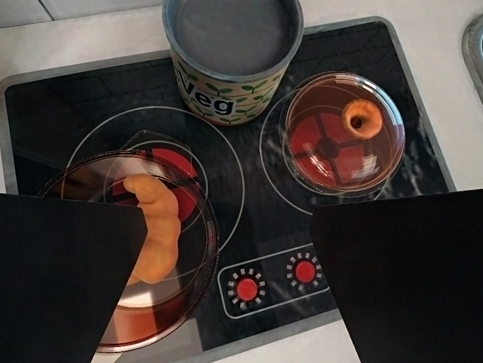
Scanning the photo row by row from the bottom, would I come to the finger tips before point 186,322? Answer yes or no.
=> no
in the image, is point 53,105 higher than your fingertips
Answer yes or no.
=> yes
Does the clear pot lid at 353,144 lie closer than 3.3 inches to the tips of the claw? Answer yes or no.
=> no
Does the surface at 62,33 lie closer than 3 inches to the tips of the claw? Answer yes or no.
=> no
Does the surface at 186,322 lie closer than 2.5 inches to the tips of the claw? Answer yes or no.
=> no
